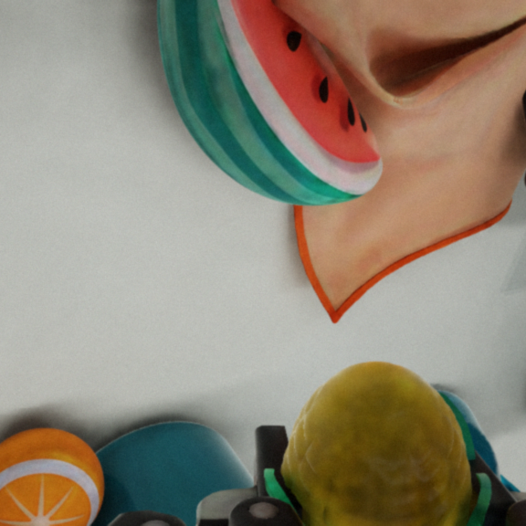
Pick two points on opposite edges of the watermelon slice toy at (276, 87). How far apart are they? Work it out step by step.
Real span: about 6.1 cm
Endpoints: (192, 137), (328, 57)
Apparent span = sqrt((328 - 192)^2 + (137 - 57)^2) = 158 px
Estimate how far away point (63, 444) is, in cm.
32.9
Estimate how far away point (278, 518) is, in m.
0.120
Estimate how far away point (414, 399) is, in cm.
12.0
